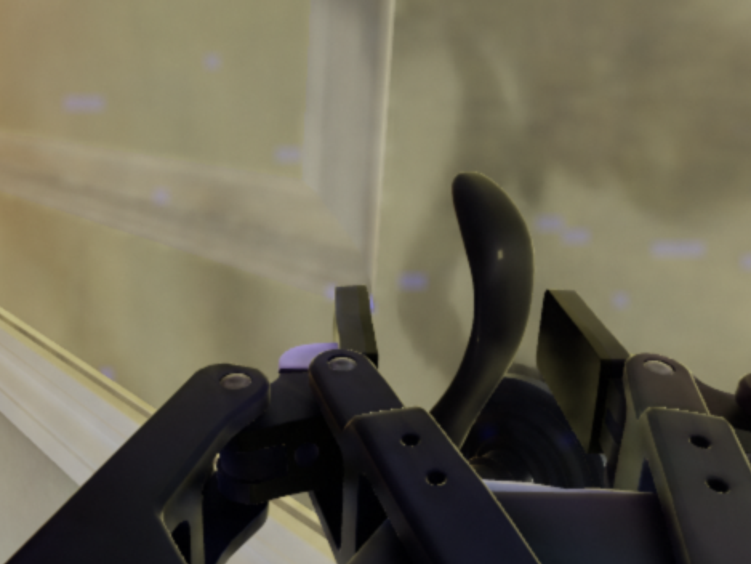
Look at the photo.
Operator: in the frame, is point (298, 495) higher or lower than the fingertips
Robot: lower
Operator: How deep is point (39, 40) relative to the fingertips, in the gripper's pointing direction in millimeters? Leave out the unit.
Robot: 360
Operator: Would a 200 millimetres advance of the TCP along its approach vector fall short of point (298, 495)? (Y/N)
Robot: N
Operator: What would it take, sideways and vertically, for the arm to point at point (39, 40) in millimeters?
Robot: left 234 / up 54
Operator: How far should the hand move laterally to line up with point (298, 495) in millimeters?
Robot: left 46
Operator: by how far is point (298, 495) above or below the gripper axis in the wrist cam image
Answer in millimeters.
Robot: down 138
